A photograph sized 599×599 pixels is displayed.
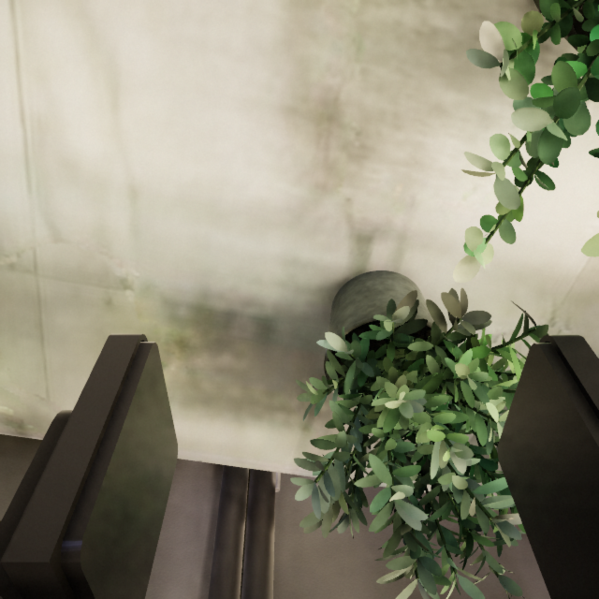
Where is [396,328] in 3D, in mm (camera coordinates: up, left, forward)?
(-13, -44, 234)

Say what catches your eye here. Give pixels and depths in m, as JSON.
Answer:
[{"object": "green leafy plant", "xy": [563, 101], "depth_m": 0.127}, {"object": "green bushy plant", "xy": [387, 356], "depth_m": 0.236}]

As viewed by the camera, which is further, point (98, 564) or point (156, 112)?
point (156, 112)

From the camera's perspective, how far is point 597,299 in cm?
31.2

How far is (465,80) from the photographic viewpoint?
23.8cm

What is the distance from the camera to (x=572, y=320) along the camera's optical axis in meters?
0.32

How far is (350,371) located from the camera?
0.751ft

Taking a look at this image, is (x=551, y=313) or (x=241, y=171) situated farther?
(x=551, y=313)

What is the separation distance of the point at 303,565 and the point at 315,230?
283 millimetres

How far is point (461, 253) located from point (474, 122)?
7.4 centimetres

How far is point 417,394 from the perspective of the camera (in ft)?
0.59

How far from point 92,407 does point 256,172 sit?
20.9 cm

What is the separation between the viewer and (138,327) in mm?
325

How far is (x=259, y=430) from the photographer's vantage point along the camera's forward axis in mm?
385

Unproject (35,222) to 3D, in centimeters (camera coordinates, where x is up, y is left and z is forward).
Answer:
(4.2, 14.3, 28.1)

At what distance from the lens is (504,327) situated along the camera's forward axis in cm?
32.5

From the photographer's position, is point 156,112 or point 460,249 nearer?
point 156,112

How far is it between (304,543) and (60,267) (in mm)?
293
